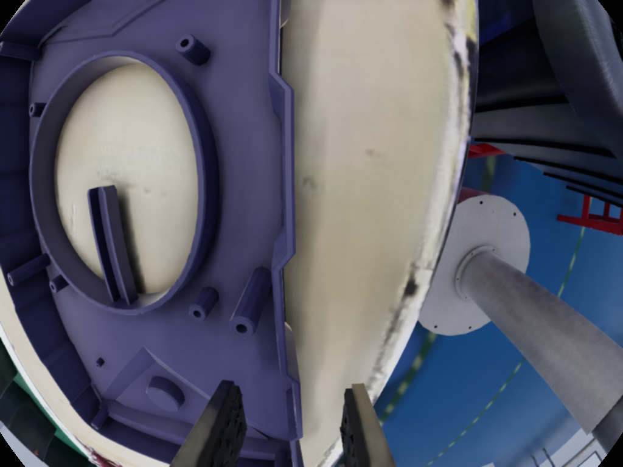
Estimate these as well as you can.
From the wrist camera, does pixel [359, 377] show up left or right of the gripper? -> Right, that's it.
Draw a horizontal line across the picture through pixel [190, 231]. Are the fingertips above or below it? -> In the picture, the fingertips are below pixel [190, 231].
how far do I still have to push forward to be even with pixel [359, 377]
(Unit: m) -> 0.041 m along the approach axis.
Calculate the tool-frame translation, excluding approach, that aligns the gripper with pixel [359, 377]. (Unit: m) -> Shift 0.031 m right and 0.017 m down.
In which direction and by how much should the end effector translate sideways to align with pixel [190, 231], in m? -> Estimate: 0.040 m left.
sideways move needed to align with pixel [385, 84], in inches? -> Close to 1.3 in right.
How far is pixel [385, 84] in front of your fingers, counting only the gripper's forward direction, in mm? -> Looks like 14 mm.
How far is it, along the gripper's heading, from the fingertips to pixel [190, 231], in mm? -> About 25 mm along the axis.
